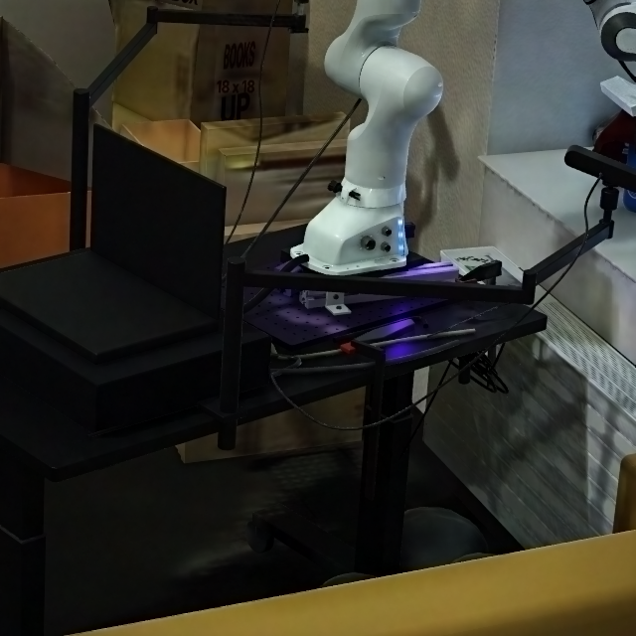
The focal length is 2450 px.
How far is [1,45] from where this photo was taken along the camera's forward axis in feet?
18.644

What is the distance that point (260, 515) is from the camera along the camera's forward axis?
500.2 cm

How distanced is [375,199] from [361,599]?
143.9 centimetres

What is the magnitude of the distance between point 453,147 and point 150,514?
1012mm

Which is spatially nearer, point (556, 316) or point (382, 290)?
point (382, 290)

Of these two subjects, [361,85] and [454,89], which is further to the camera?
[454,89]

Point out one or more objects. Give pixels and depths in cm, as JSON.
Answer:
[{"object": "laptop computer", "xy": [166, 205], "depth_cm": 407.0}]

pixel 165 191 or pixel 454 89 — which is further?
pixel 454 89

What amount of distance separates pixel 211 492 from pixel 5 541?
121.1 cm

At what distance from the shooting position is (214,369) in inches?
156.69

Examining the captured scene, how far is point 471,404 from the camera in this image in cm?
495.9

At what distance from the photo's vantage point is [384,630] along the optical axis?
2.980 metres

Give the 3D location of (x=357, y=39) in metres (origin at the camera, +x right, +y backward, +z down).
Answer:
(0.069, -4.301, -0.489)

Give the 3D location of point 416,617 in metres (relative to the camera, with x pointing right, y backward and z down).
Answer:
(0.122, -3.013, 0.368)

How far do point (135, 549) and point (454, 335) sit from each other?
1.070 meters

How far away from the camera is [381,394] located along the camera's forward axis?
4.165 m

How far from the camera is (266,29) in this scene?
5825mm

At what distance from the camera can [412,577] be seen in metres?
3.103
